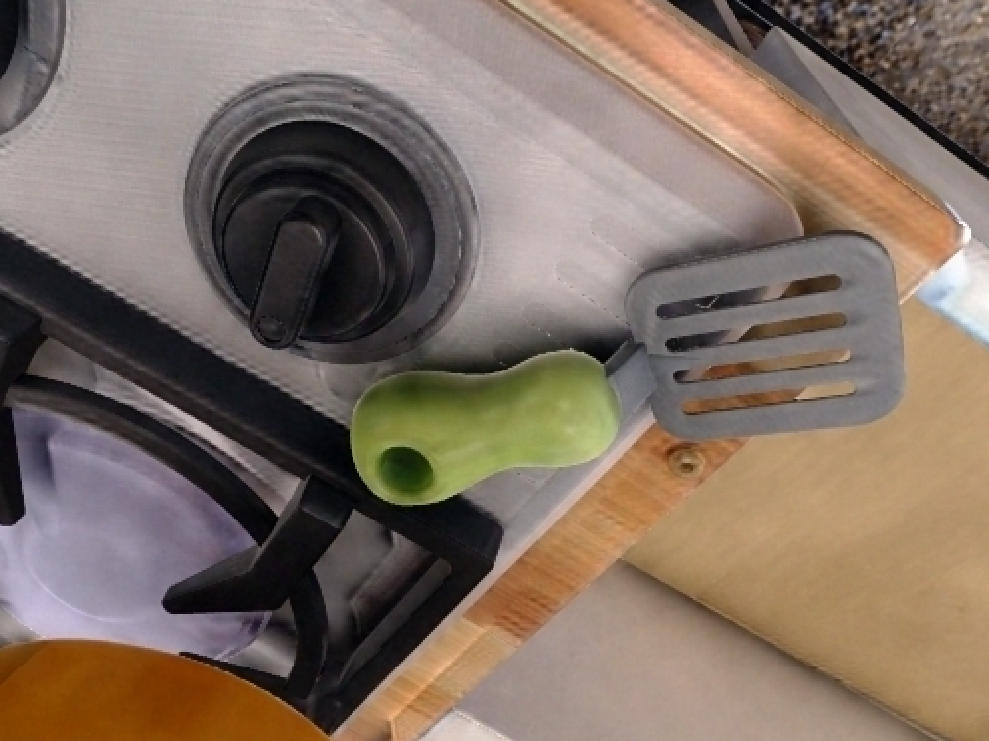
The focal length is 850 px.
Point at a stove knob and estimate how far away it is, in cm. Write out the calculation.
Position in the image: (279, 209)
Opposite edges: (271, 127), (371, 333)
Size in pixels = sqrt((371 - 271)^2 + (333 - 127)^2) = 229 px
Real size ≈ 3.5 cm
Distance from the camera = focal length * real size / size in pixels = 850 * 3.5 / 229 = 13.0 cm
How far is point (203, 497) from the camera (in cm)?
17.7
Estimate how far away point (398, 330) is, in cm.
14.7
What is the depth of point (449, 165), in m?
0.129
